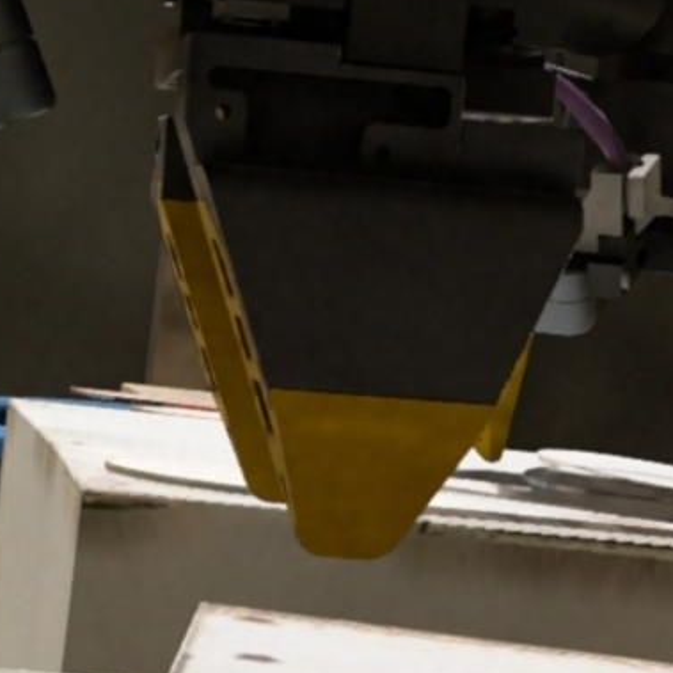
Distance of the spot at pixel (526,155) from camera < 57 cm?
Yes.

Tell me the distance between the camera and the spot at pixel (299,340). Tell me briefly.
38.3 cm.

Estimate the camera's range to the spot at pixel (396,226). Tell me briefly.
It's about 38.3 cm away.

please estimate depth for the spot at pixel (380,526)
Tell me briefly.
It's about 40.3 cm away.

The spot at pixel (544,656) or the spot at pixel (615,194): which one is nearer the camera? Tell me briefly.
Going with the spot at pixel (544,656).

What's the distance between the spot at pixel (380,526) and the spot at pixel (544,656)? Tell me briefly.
Best guess: 18.6 cm.

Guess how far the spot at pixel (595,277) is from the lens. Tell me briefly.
81.2 cm, roughly.

